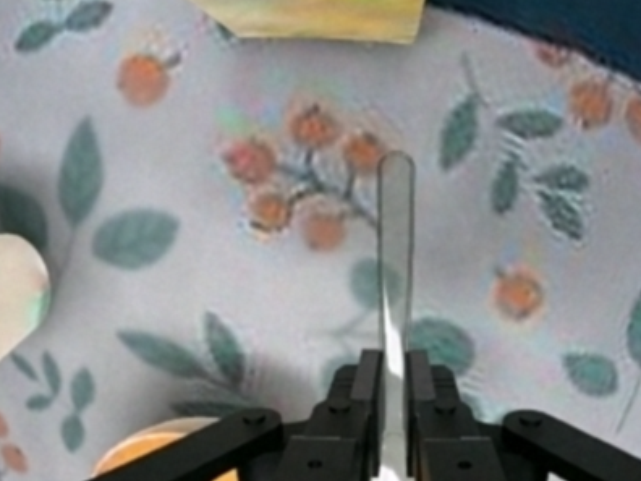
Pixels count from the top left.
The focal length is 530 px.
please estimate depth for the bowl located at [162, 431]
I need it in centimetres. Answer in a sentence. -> From where the picture was taken, the bowl located at [162, 431] is about 18.9 cm away.
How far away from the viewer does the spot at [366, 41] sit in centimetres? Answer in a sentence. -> The spot at [366, 41] appears at a camera distance of 20.7 cm.
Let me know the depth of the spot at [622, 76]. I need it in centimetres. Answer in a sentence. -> The range from the camera to the spot at [622, 76] is 19.4 cm.
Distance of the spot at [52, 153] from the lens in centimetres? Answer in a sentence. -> From the look of it, the spot at [52, 153] is 23.2 cm from the camera.
